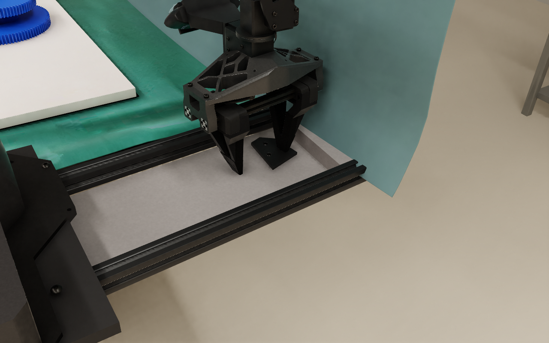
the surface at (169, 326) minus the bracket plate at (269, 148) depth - 68.3 centimeters
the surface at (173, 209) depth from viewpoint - 54.6 centimeters
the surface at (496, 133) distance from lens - 210.7 centimeters
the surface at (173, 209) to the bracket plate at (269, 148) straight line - 14.5 centimeters
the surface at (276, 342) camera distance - 129.0 centimeters
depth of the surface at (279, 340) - 129.5 centimeters
